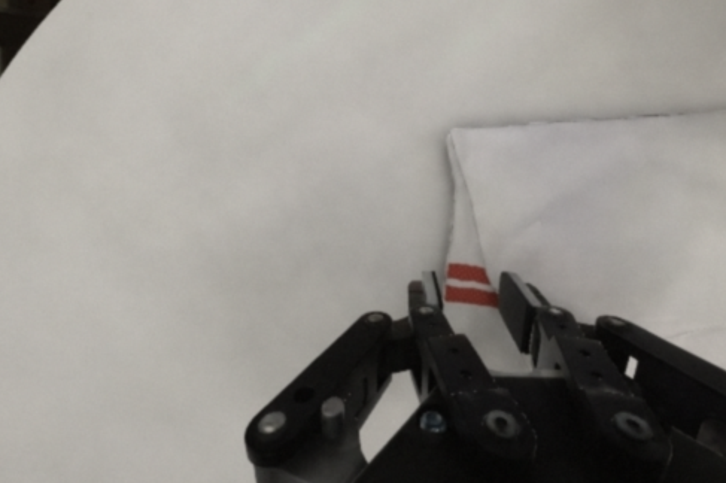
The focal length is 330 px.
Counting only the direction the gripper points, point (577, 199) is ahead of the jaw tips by 25 mm.
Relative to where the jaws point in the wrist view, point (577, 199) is 42 mm up.
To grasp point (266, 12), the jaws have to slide left.
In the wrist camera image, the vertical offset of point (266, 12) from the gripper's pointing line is 132 mm up.
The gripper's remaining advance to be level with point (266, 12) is 34 mm.
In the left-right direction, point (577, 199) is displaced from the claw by 64 mm to the right.
